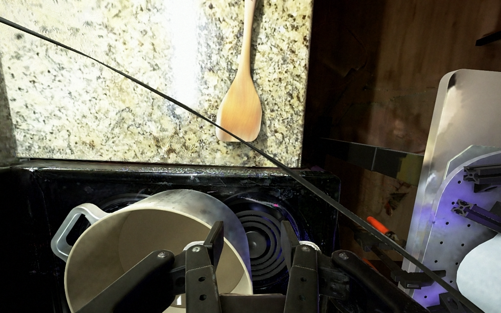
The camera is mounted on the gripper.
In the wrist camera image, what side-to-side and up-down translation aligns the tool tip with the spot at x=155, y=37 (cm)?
18.2cm left / 27.0cm up
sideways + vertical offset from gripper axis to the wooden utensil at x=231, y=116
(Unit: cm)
3.7cm left / 12.0cm up
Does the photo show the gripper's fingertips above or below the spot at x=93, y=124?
below
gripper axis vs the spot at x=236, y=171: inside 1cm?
no
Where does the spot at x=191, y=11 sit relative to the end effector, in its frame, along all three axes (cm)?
11.0cm left / 31.2cm up / 21.6cm forward
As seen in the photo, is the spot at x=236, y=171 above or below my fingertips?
above
